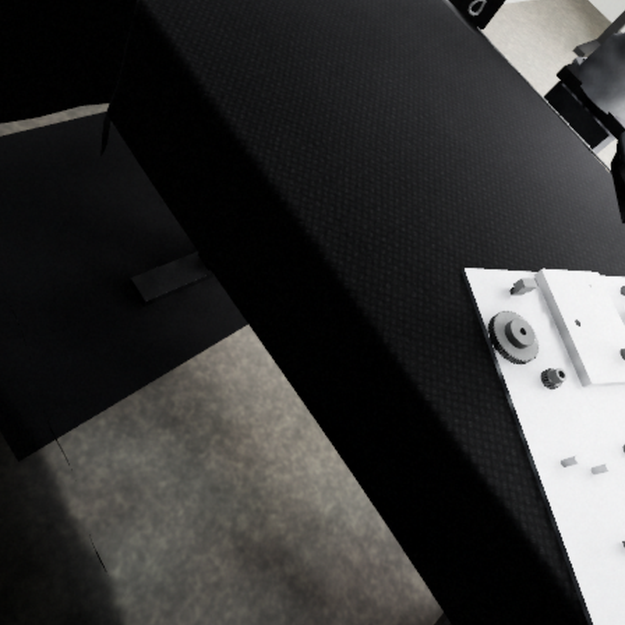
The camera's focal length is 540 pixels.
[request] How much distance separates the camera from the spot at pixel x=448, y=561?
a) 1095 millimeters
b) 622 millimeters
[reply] b
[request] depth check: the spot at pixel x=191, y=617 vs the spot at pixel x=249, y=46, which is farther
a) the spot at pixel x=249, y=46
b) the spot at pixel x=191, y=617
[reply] b
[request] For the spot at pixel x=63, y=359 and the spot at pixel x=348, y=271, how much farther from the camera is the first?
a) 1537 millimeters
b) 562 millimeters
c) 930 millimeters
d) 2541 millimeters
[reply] b
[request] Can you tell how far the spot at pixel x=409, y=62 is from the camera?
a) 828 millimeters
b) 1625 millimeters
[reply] a
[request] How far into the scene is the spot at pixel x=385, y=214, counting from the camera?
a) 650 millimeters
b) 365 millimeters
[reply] a
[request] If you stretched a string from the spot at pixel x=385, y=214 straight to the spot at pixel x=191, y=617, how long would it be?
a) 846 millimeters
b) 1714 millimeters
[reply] a
